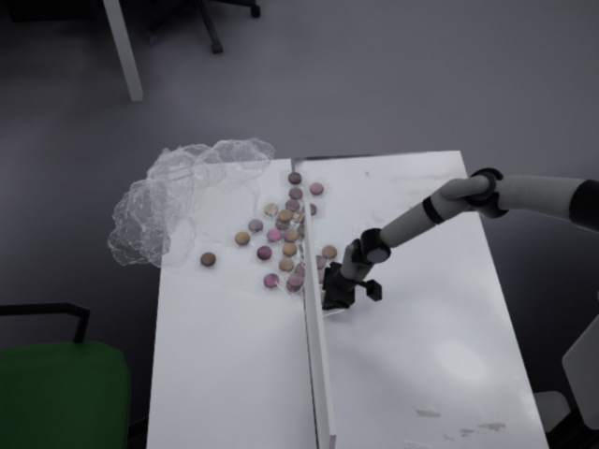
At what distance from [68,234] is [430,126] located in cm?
171.6

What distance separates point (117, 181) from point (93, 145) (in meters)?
0.26

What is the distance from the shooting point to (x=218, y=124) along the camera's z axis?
302.6 cm

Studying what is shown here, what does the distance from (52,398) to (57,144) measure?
1555mm

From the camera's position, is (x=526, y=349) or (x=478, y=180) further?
(x=526, y=349)

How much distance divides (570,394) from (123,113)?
2300 mm

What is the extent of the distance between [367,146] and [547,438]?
1567mm

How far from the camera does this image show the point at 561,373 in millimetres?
2306

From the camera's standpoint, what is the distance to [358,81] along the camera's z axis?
10.510 ft

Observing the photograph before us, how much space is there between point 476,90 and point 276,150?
1074 millimetres

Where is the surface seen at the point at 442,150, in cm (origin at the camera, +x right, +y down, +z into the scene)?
(66.3, -34.5, 293.7)

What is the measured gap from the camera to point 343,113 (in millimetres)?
3072

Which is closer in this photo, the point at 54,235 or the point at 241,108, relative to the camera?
the point at 54,235

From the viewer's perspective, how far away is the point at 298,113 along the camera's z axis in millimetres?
3071

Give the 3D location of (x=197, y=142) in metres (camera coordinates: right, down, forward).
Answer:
(-0.475, -0.383, 2.959)

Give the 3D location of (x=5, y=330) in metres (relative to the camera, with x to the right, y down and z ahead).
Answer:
(-1.116, 0.403, 2.399)

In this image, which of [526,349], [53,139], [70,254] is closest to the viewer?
[526,349]

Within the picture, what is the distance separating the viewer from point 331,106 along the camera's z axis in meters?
3.10

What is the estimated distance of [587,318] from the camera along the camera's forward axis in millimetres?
2436

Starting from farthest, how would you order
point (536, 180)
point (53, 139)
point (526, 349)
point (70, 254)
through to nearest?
point (53, 139), point (70, 254), point (526, 349), point (536, 180)

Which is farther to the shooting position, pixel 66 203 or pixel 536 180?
pixel 66 203

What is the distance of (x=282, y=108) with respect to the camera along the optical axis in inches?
121.78

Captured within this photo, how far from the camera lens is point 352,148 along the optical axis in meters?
2.94
